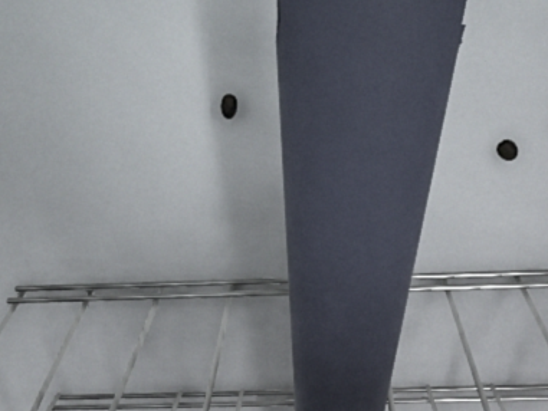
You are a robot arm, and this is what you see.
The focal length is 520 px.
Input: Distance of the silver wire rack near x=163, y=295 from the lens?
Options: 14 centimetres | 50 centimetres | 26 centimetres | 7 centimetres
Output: 26 centimetres
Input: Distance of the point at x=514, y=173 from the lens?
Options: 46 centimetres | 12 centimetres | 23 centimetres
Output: 23 centimetres
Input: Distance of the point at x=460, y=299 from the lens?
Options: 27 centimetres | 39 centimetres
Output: 27 centimetres
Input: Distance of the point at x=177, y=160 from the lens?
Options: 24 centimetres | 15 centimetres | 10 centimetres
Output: 24 centimetres
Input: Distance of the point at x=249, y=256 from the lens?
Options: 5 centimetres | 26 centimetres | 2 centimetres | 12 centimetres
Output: 26 centimetres
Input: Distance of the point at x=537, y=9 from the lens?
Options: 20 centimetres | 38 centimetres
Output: 20 centimetres
